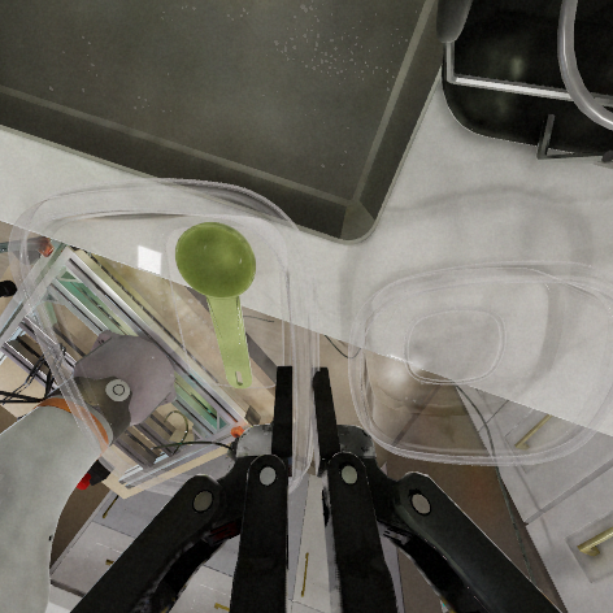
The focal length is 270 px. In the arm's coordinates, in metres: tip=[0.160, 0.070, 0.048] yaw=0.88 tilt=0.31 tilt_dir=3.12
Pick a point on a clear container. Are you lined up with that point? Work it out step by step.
Clear container: at (499, 405)
Spot straight below the gripper: (324, 283)
Error right in the image ≈ 0.165 m
Error up in the image ≈ -0.106 m
Image right, in the arm's axes = (cos(yaw), sin(yaw)) = (cos(0.88), sin(0.88)) = (0.637, 0.771)
Image up, in the arm's axes = (-sin(yaw), cos(yaw)) = (-0.771, 0.637)
Move = error right × image right + error up × image up = 0.165 × (0.637, 0.771) + (-0.106) × (-0.771, 0.637) = (0.187, 0.060) m
New position = tip + move = (0.160, 0.070) + (0.187, 0.060) = (0.347, 0.130) m
Distance to move = √(0.187² + 0.060²) = 0.196 m
Lined up (within 0.02 m)? 0.196 ≥ 0.02, so no
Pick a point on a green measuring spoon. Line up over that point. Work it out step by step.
Green measuring spoon: at (222, 256)
Spot straight below the gripper: (324, 283)
Error right in the image ≈ -0.054 m
Error up in the image ≈ 0.041 m
Image right, in the arm's axes = (cos(yaw), sin(yaw)) = (cos(0.88), sin(0.88)) = (0.637, 0.771)
Image up, in the arm's axes = (-sin(yaw), cos(yaw)) = (-0.771, 0.637)
Move = error right × image right + error up × image up = -0.054 × (0.637, 0.771) + 0.041 × (-0.771, 0.637) = (-0.066, -0.016) m
New position = tip + move = (0.160, 0.070) + (-0.066, -0.016) = (0.094, 0.054) m
Distance to move = √((-0.066)² + (-0.016)²) = 0.068 m
Lined up to begin with (within 0.02 m)? 0.068 ≥ 0.02, so no
